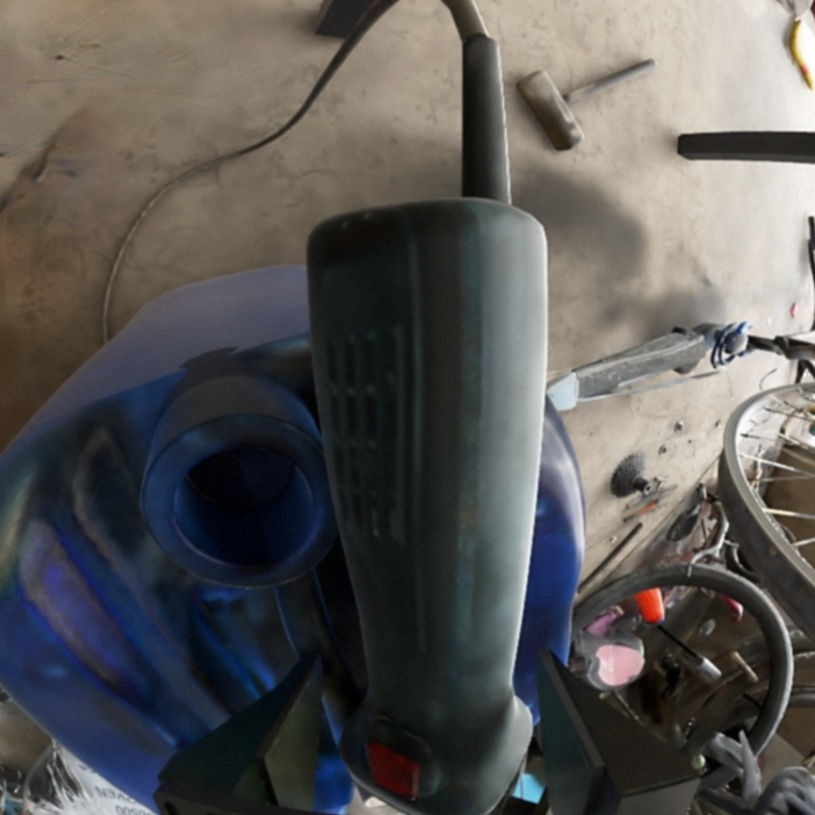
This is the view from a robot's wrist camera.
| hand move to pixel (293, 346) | left: 49 millimetres, up: 125 millimetres and forward: 7 millimetres |
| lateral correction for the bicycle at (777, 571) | right: 228 millimetres |
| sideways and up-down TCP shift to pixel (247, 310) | left: 96 millimetres and up: 152 millimetres |
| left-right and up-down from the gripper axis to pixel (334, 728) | left: 45 millimetres and down: 46 millimetres |
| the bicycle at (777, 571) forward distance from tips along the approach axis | 81 millimetres |
